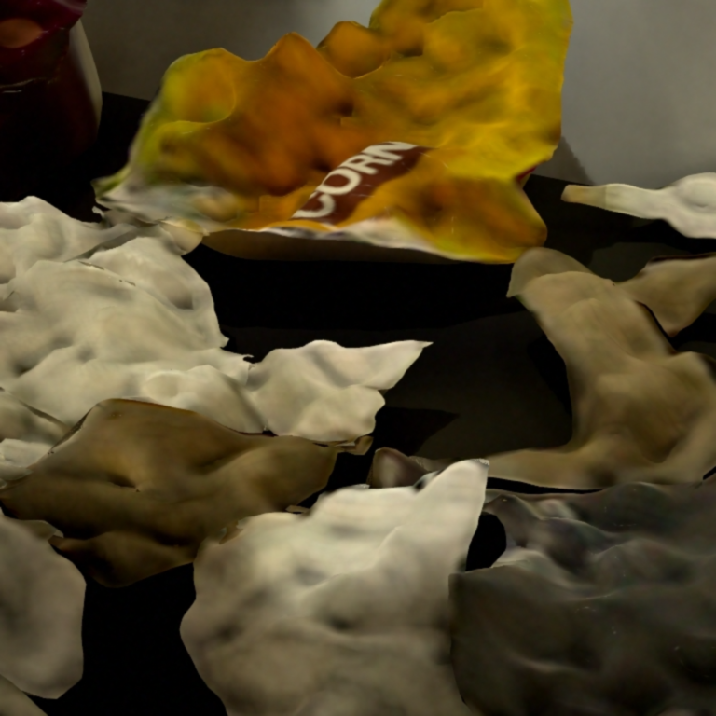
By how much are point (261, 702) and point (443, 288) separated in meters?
0.19

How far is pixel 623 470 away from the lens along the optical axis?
354 mm

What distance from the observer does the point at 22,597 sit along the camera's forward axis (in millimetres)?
298

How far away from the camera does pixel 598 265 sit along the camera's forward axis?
472mm

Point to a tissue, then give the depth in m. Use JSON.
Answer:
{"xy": [696, 211], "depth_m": 0.495}

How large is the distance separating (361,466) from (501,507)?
0.07m

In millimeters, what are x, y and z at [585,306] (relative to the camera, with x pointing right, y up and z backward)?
(45, 10, -358)

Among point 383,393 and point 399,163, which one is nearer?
point 383,393

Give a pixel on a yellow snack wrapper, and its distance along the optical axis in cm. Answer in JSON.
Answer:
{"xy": [442, 130], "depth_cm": 46.3}

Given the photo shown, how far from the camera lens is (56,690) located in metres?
0.30

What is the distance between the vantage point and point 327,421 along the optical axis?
1.187ft

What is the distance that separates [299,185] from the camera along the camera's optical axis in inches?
18.81

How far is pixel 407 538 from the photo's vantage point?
0.28m

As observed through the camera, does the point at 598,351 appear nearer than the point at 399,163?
Yes

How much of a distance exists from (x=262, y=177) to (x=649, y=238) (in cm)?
10.5

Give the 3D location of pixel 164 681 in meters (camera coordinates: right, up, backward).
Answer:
(-0.033, -0.056, -0.312)

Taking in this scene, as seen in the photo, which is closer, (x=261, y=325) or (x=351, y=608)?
(x=351, y=608)

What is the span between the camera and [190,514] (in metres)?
0.32

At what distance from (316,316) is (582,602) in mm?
169
